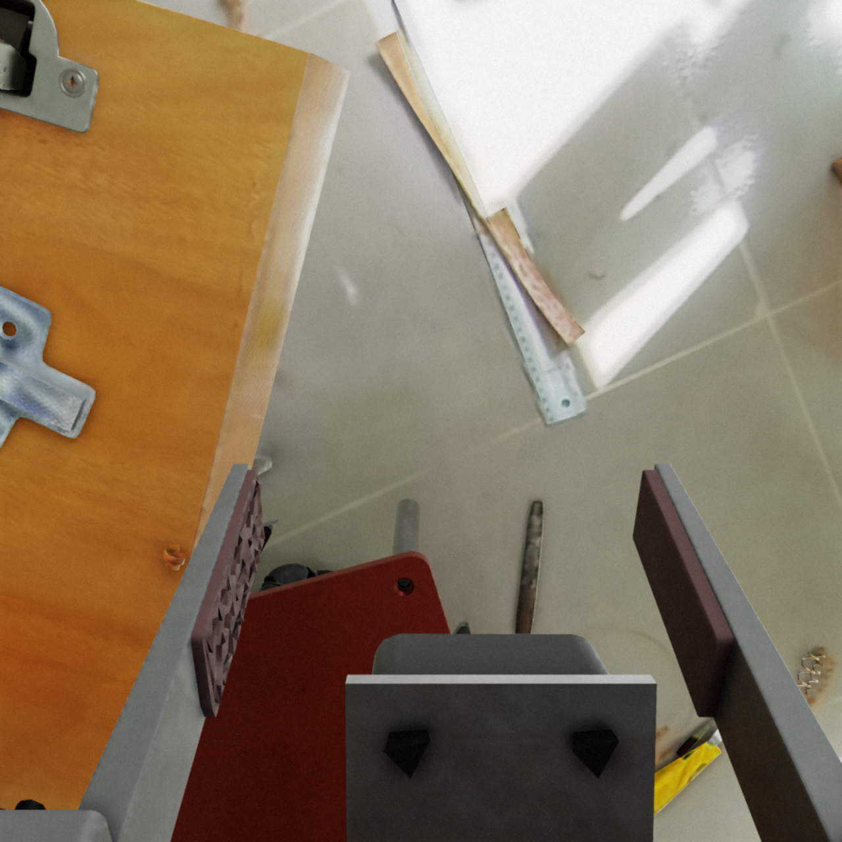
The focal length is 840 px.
(1) how do i move the hand so it points straight at pixel (160, 620), left/right and up/down
a: 0.102 m left, 0.103 m down b: 0.102 m left, 0.103 m up c: 0.102 m right, 0.103 m up d: 0.102 m right, 0.103 m down
Solution: a: 0.102 m left, 0.103 m down
(2) How deep is pixel (106, 460) relative to the fingertips, in the gripper's pointing direction?
a: 0.045 m b: 0.089 m
Solution: b: 0.089 m
(3) Which side of the fingers is pixel (106, 460) on, and how far over?
a: 0.116 m left b: 0.116 m right
Solution: a: 0.116 m left
(4) Align with pixel (47, 739): left or right?
a: right b: left
Solution: b: left
(5) How far to go forward till I'm level with pixel (47, 739)?
a: 0.040 m b: 0.062 m
Solution: b: 0.062 m
(6) How far forward until the jaws are level with pixel (160, 620)?
a: 0.074 m b: 0.036 m
Solution: a: 0.074 m
